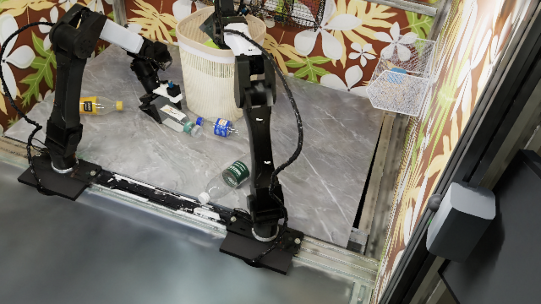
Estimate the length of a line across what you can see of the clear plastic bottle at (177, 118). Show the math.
Physical size ≈ 6.6 cm
Edge pixels: (171, 129), (181, 111)
Size in pixels = sqrt((181 - 171)^2 + (129 - 111)^2) = 21 px
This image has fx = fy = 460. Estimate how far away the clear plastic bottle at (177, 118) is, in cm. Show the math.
Depth = focal length * physical size / size in pixels = 460 * 6.6 / 21 = 144.6 cm
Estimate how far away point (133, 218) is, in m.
1.239
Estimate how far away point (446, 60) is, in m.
0.941
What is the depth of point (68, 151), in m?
1.256
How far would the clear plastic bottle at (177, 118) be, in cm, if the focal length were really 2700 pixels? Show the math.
Depth = focal length * physical size / size in pixels = 2700 * 6.6 / 21 = 848.6 cm
